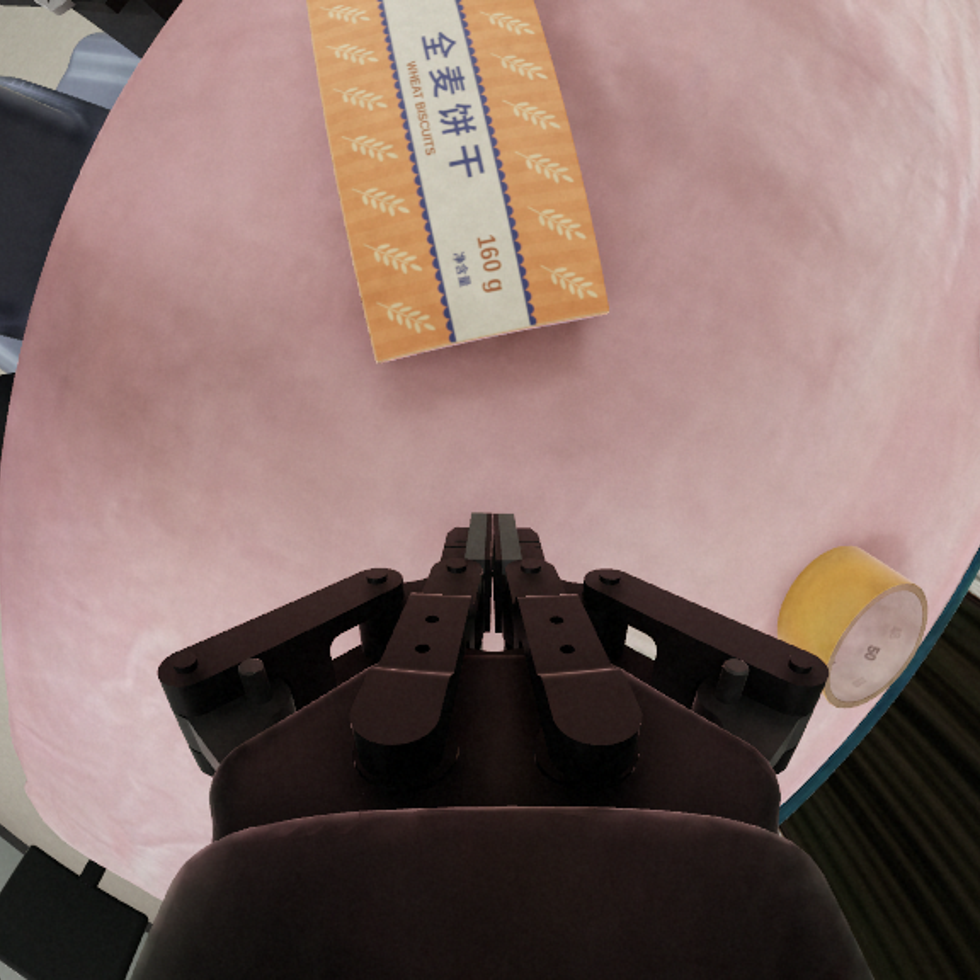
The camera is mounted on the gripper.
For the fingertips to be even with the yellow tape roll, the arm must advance 4.3 centimeters.
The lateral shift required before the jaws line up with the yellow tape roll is 19.1 centimeters to the right.
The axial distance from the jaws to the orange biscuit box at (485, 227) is 4.1 centimeters.
